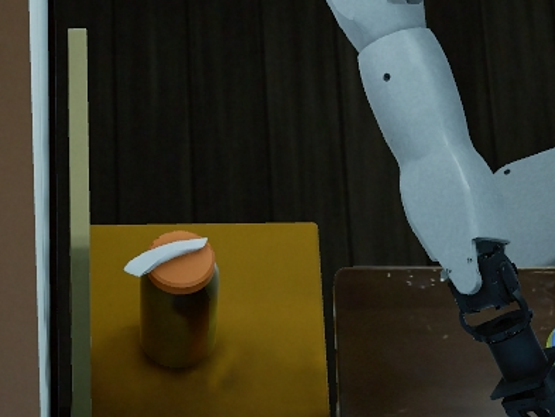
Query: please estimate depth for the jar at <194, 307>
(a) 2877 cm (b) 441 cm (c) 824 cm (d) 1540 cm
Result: b
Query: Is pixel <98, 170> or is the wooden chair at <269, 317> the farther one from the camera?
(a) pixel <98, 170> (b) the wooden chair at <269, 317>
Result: a
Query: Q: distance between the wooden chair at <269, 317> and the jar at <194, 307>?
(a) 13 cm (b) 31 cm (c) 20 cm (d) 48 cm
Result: c
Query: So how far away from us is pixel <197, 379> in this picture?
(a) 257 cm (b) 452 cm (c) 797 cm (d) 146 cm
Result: b
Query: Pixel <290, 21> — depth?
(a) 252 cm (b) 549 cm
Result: b
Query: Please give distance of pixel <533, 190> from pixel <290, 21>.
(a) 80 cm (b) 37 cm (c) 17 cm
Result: a
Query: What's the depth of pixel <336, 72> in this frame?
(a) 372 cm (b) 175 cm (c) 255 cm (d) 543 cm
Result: d
